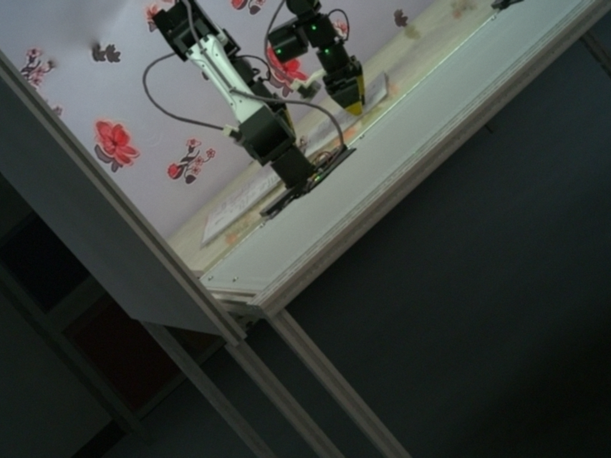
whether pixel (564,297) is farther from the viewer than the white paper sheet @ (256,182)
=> yes
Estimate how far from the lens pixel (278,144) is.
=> Maybe 4.01 m.
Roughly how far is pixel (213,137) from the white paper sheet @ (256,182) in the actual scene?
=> ~0.36 m
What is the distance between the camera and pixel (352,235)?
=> It's about 3.43 m away.
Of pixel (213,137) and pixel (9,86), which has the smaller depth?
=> Pixel (9,86) is closer.
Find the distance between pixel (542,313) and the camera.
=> 5.22 m, roughly.
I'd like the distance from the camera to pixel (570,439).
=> Somewhere near 4.36 m.
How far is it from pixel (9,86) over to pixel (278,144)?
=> Best guess: 0.62 m.
